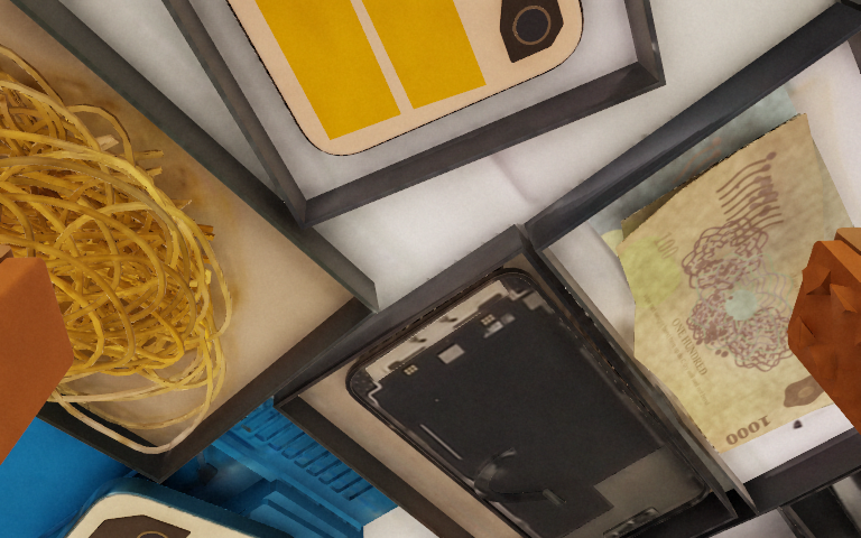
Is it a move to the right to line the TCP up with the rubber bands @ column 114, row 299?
No.
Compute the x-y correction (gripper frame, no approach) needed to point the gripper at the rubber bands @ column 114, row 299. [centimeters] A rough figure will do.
Left 8 cm, down 6 cm.
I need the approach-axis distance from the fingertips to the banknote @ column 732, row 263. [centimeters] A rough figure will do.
13 cm.
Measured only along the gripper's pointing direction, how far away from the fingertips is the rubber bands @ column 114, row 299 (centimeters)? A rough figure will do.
10 cm.
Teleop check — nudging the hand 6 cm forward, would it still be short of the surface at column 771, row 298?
Yes.
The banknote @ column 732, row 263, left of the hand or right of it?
Right.
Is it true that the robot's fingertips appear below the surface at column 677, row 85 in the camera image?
Yes.
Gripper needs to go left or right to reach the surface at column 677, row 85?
Right.
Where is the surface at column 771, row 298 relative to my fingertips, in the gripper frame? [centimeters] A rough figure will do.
Right 12 cm, down 8 cm, forward 14 cm.
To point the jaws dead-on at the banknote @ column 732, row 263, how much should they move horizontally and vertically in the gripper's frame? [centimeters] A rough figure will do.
Right 10 cm, down 7 cm.
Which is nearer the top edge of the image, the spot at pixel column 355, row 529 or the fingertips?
The fingertips.
